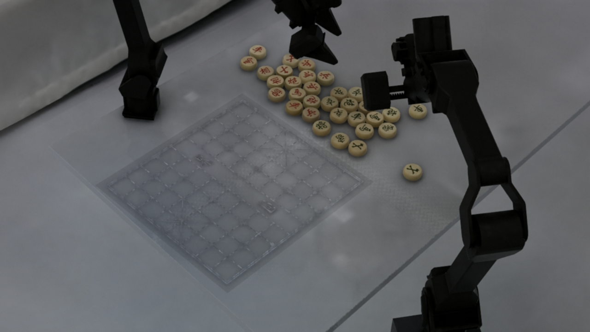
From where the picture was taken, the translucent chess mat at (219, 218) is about 6 ft away.
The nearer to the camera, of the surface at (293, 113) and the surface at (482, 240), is the surface at (482, 240).
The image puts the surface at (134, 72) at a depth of 7 ft.
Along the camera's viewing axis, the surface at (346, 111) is 7 ft out.
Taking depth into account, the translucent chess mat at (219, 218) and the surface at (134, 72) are 1 ft apart.
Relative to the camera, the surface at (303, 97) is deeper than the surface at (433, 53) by 2 ft.
